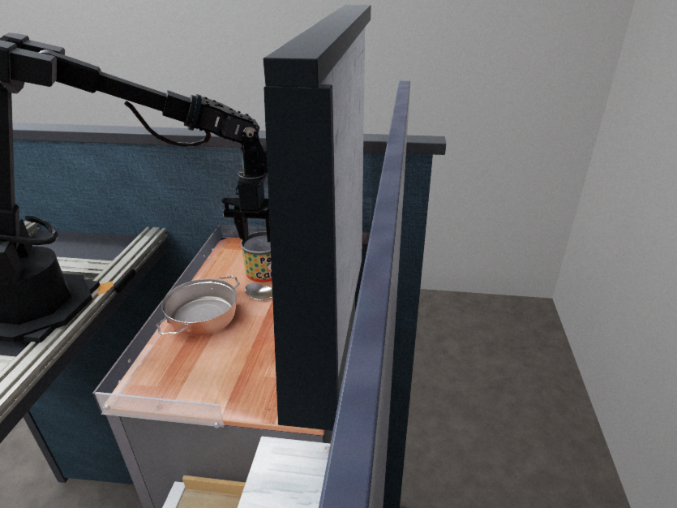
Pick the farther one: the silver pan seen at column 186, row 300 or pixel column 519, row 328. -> pixel column 519, row 328
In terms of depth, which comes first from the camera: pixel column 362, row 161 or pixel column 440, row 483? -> pixel column 362, row 161
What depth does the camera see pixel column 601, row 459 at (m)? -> 1.51
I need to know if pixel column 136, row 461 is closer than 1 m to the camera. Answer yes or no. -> yes
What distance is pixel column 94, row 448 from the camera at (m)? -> 1.37
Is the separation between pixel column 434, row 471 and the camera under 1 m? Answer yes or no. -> no
